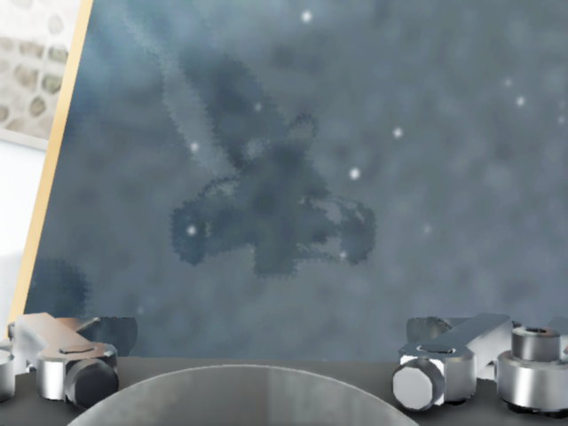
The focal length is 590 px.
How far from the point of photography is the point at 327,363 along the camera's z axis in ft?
0.336

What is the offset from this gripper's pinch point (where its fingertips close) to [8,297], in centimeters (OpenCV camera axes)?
(-34.8, 7.1, 55.4)

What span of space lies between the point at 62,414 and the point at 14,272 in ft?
2.439

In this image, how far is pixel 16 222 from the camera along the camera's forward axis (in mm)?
740

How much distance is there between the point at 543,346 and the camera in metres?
0.077

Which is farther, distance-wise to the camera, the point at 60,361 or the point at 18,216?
the point at 18,216

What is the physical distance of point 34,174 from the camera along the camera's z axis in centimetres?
73.4

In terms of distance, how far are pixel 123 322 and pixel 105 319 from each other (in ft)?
0.061

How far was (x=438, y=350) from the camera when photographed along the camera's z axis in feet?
0.274

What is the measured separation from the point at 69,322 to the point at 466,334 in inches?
3.93

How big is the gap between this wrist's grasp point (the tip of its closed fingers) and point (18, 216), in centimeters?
63.8

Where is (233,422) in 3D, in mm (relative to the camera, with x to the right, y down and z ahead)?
(-3, 14, 39)

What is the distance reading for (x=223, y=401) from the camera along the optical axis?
43 mm

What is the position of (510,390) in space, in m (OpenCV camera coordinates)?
(0.030, 0.024, 0.078)

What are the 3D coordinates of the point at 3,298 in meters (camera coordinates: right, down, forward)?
(-0.359, 0.109, 0.749)

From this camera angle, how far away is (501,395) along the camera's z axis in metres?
0.080

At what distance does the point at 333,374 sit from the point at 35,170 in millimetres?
719

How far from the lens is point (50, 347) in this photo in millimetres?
86

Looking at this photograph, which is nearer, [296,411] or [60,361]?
[296,411]

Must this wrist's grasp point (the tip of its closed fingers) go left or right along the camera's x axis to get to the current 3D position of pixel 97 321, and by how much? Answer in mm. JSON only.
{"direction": "left", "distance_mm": 44}

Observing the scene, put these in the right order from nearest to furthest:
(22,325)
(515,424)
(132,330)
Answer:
(515,424)
(22,325)
(132,330)

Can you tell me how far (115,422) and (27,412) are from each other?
40 mm

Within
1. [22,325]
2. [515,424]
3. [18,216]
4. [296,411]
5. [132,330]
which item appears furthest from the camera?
[18,216]

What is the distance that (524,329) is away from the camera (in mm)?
81

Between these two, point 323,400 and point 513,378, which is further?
point 513,378

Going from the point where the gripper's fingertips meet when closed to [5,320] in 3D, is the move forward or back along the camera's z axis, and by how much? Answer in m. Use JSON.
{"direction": "forward", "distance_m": 0.556}
